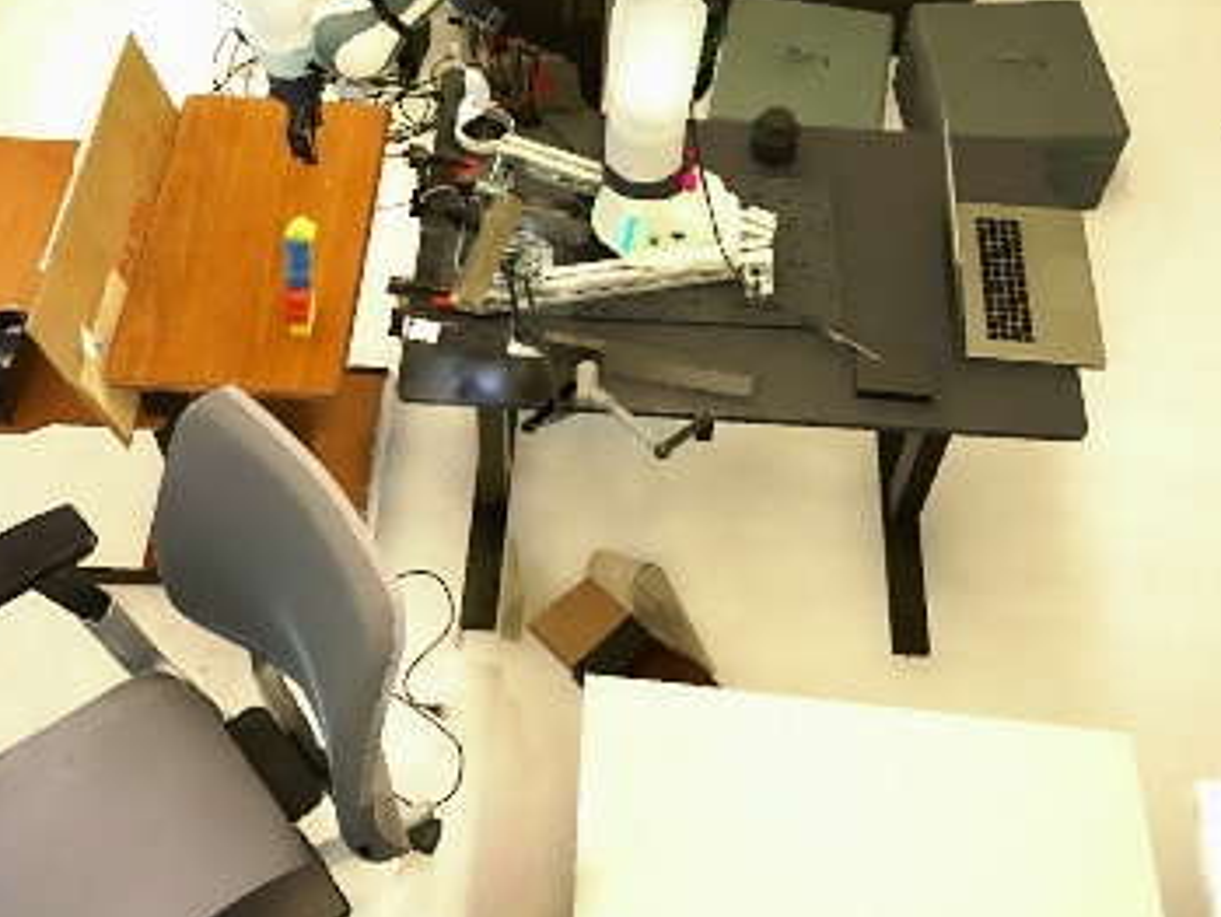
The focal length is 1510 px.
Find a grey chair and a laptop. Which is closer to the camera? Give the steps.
Grey chair: pixel (134, 838), depth ≈ 202.3 cm
Laptop: pixel (1012, 302), depth ≈ 228.6 cm
Depths: 202.3 < 228.6
Closer: grey chair
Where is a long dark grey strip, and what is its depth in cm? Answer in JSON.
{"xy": [617, 362], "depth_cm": 220.4}
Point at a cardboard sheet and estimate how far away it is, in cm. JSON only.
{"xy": [78, 271], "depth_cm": 220.6}
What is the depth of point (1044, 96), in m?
3.30
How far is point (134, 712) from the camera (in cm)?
213.6
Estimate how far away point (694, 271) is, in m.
2.27
